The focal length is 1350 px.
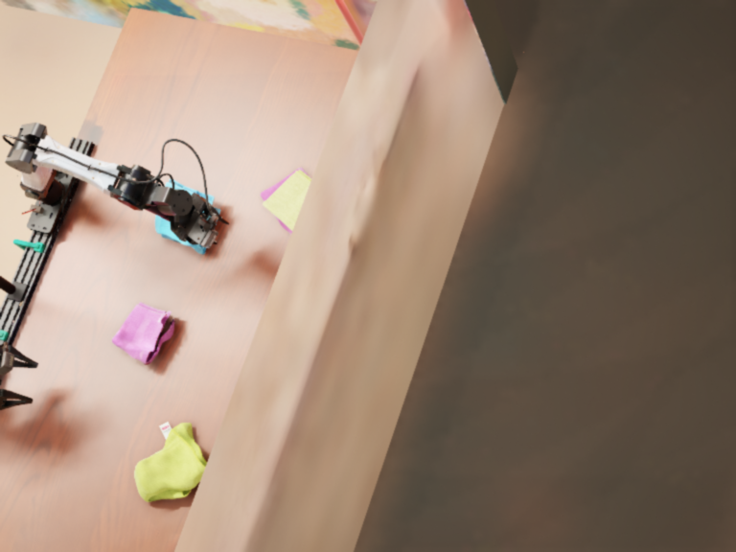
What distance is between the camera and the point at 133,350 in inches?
123.47

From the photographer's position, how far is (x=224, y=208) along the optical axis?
10.625 feet

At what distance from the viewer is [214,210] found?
3.026 metres

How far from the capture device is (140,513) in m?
3.041

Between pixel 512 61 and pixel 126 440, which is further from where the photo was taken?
pixel 512 61

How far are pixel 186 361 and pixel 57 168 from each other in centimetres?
54.3

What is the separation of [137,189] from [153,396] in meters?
0.508

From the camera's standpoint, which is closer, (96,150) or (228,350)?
(228,350)

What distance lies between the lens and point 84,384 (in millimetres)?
3184

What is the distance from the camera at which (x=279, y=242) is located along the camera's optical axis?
10.397 feet

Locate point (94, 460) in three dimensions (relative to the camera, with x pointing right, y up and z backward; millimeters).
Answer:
(-629, -424, -3114)

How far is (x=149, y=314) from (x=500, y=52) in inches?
50.85

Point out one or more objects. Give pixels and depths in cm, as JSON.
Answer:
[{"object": "purple cloth", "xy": [138, 332], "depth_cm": 316.9}, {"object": "green cloth", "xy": [172, 477], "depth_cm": 300.2}]

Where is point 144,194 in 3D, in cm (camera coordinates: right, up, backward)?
(-48.8, 17.9, -295.6)

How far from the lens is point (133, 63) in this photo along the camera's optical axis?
3447mm

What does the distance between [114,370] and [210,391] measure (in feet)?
0.828

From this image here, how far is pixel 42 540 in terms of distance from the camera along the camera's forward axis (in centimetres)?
308.3
